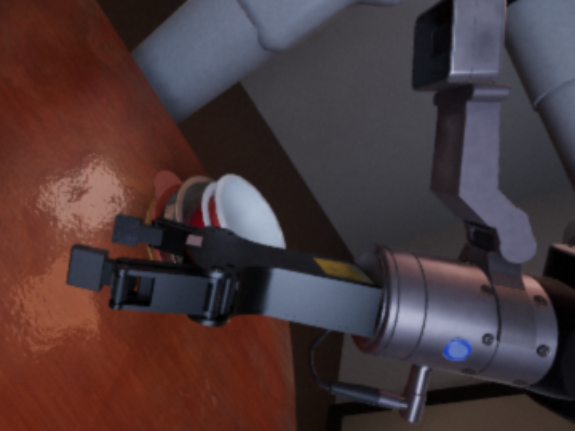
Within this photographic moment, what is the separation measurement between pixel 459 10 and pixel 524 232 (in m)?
0.11

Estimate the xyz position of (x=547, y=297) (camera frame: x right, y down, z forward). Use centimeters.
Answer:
(11.2, 3.5, 23.6)

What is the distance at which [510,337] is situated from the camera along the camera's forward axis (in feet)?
0.73

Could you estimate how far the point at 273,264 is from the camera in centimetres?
21.6

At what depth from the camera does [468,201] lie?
226 mm

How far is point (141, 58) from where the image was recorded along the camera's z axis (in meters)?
0.66

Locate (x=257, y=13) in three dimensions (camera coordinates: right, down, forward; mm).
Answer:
(-52, -308, 592)

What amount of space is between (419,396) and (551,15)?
504 millimetres

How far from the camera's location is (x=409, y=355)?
0.23 metres

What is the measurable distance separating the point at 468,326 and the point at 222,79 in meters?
0.57

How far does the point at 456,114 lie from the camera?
22.8 centimetres

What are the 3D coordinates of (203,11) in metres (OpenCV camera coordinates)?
(-0.139, -0.328, 0.603)

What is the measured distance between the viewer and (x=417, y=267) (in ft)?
0.74

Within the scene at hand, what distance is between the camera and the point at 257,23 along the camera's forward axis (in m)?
0.60

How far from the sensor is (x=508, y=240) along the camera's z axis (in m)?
0.23
